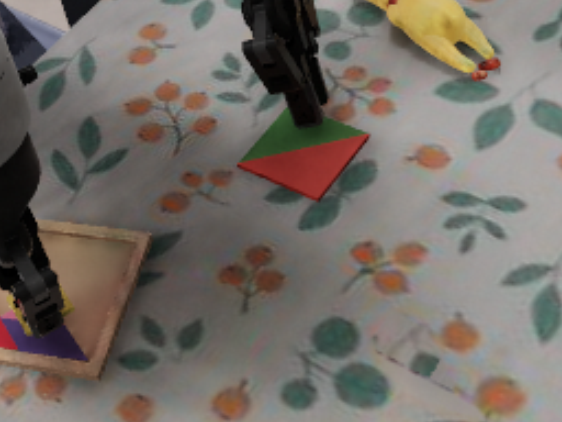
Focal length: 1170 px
**Question:** How far away does the yellow rubber chicken at pixel (413, 12) sit from the point where this was shot?
A. 49.1 cm
B. 91.1 cm
**Answer:** B. 91.1 cm

**Question:** Measure the straight-line distance from the yellow rubber chicken at pixel (413, 12) to the wooden tangram tray at pixel (110, 273).
A. 14.6 cm
B. 31.3 cm
**Answer:** B. 31.3 cm

**Question:** Camera-to-spot at (189, 330) range?
A. 249.3 cm
B. 77.9 cm
C. 43.5 cm
D. 139.3 cm
**Answer:** B. 77.9 cm

**Question:** Determine the distance from the spot at (468, 104) to the spot at (73, 253).
A. 31.3 cm
B. 63.2 cm
**Answer:** A. 31.3 cm

**Question:** How far back from the lens is the wooden tangram tray at pixel (110, 273)?
A. 170.8 cm
B. 81.3 cm
**Answer:** B. 81.3 cm

**Question:** Please identify which of the spot at (192, 100) and the spot at (508, 379) is nearest the camera.
A. the spot at (192, 100)
B. the spot at (508, 379)
**Answer:** B. the spot at (508, 379)

**Question:** Is the spot at (159, 238) less than 140 cm away from where the picture was taken?
A. No
B. Yes
**Answer:** B. Yes

**Question:** What's the z-distance of the spot at (468, 104) from the camera?
A. 13.7 cm
B. 47.4 cm
C. 25.5 cm
D. 88.3 cm
**Answer:** D. 88.3 cm

